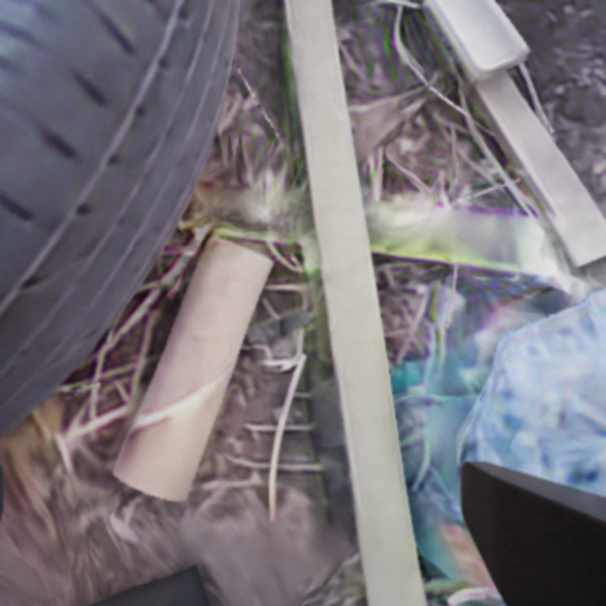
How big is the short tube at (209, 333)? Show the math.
True size ≈ 12.8 cm
Endpoints: (145, 493), (244, 246)
Apparent size = √((244 − 145)² + (493 − 246)²) = 266 px
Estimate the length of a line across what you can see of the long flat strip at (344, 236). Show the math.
True size ≈ 2.7 cm
Endpoints: (317, 241), (367, 233)
Apparent size = √((367 − 317)² + (241 − 233)²) = 51 px
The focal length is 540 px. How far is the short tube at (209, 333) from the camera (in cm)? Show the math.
Depth = focal length × true size / apparent size = 540 × 12.8 / 266 = 26.0 cm
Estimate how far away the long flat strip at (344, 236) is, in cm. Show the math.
Depth = focal length × true size / apparent size = 540 × 2.7 / 51 = 28.6 cm
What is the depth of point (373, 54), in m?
0.327
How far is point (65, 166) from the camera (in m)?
0.173
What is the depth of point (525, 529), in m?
0.081
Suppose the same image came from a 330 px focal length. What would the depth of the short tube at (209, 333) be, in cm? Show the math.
Depth = focal length × true size / apparent size = 330 × 12.8 / 266 = 15.9 cm
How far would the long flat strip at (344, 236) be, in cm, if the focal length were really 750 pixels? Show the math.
Depth = focal length × true size / apparent size = 750 × 2.7 / 51 = 39.7 cm
